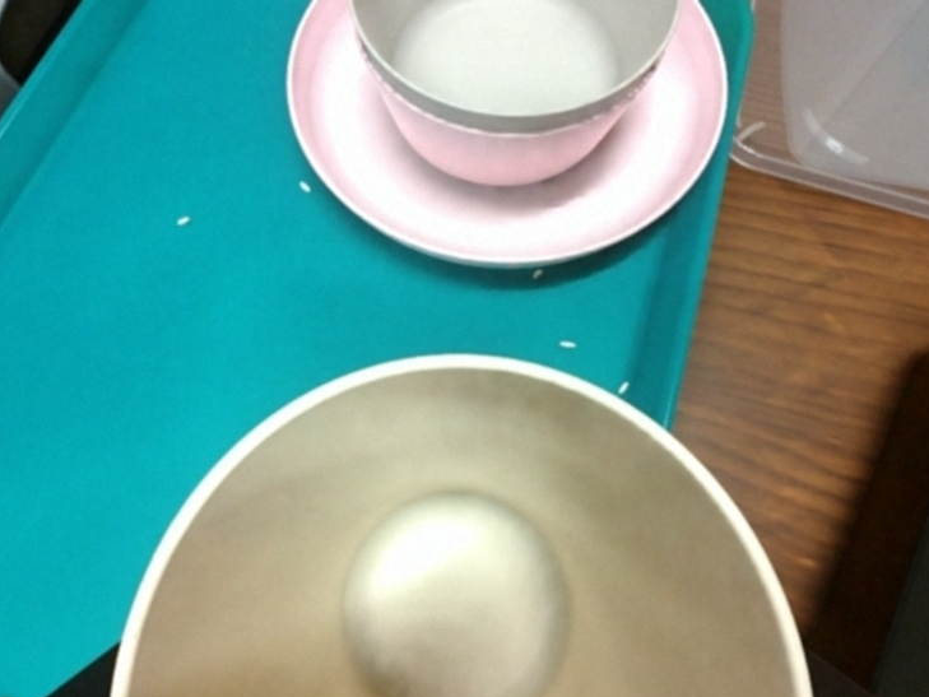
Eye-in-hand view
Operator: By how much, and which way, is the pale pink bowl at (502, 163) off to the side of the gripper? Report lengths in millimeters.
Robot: right by 21 millimeters
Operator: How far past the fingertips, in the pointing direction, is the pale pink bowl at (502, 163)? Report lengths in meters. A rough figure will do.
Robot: 0.15 meters
